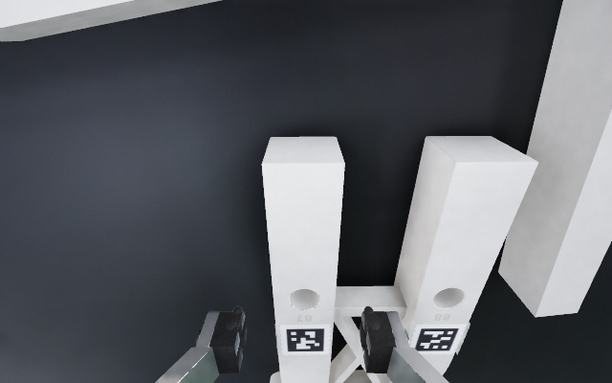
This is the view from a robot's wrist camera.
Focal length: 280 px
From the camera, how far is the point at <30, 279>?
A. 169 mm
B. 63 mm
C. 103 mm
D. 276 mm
A

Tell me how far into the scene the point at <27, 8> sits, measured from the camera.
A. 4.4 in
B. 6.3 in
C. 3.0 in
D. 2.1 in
C

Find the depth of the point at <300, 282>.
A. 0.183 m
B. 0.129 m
B

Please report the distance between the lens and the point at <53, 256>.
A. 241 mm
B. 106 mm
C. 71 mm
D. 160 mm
D

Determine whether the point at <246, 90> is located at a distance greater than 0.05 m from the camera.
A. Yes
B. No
A

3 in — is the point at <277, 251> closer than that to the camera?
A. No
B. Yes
A

